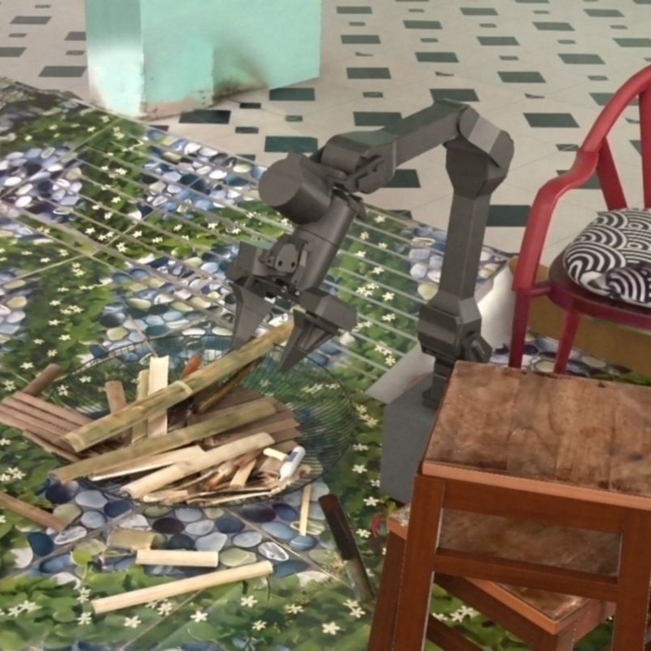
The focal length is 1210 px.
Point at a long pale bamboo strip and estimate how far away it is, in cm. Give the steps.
Position in the image: (98, 604)
Edge pixels: (93, 607), (271, 565)
Apparent size = √((271 - 93)² + (607 - 565)²) = 183 px
True size ≈ 24.2 cm
Distance = focal length · true size / apparent size = 1210 · 24.2 / 183 = 160.0 cm
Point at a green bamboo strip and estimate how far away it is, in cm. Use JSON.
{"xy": [146, 408], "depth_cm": 185.6}
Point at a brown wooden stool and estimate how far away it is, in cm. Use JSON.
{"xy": [500, 434], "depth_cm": 123.0}
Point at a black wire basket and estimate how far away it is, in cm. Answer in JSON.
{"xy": [242, 504], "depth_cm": 165.3}
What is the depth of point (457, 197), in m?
1.592
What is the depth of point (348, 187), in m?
1.344
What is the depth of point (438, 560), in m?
1.219
